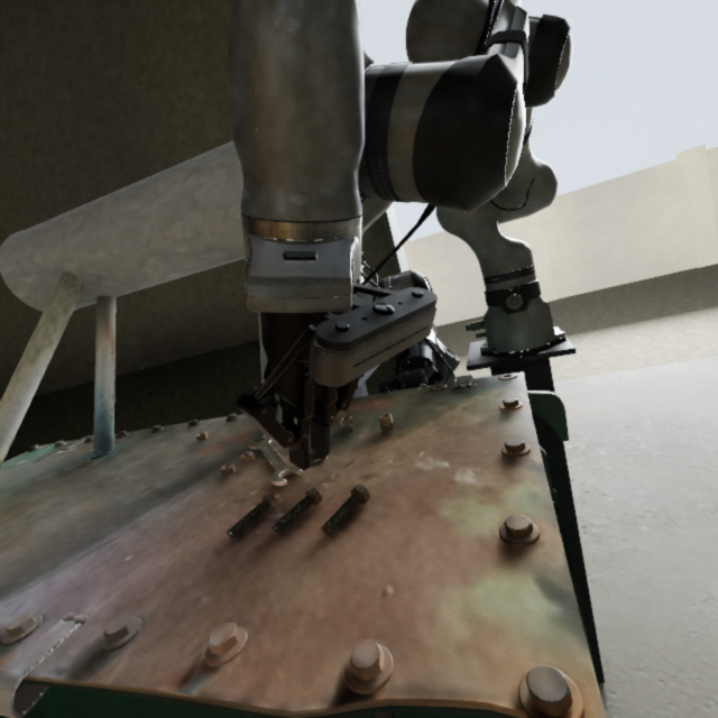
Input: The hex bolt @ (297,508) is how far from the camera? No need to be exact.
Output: The depth is 33 cm.
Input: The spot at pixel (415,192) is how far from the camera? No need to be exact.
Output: The depth is 31 cm.
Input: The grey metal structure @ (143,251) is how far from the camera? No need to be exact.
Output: The depth is 64 cm.
